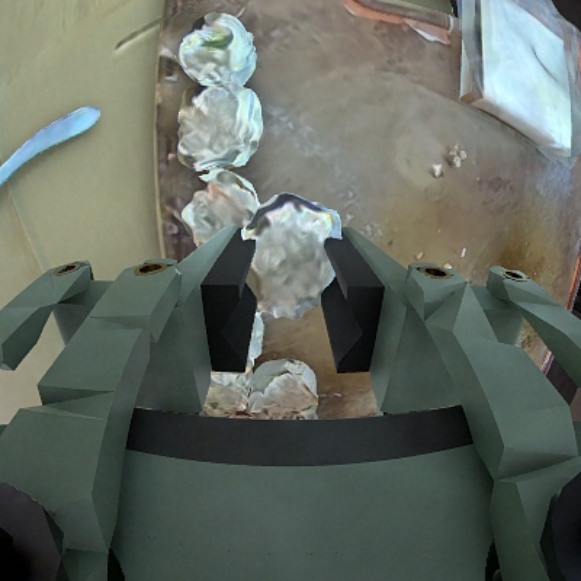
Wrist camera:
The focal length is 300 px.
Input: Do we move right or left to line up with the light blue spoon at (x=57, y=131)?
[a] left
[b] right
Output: [a] left
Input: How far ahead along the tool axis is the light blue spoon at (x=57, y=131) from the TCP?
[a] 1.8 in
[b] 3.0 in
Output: [a] 1.8 in
